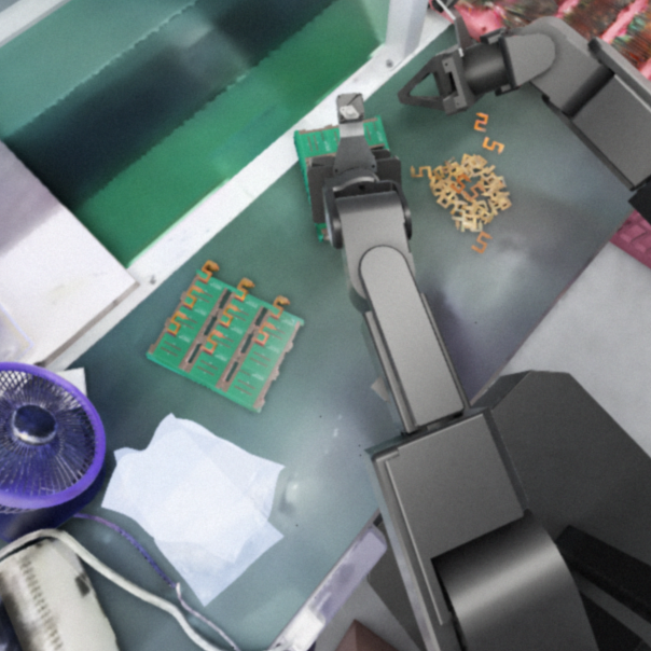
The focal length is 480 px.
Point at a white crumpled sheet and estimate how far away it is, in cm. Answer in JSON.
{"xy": [210, 532], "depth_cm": 51.1}
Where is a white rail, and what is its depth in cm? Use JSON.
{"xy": [233, 204], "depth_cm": 62.5}
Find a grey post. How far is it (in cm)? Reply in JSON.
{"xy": [406, 5], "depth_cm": 61.4}
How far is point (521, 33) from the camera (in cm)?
50.6
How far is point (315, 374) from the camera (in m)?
0.568
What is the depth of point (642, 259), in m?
1.415
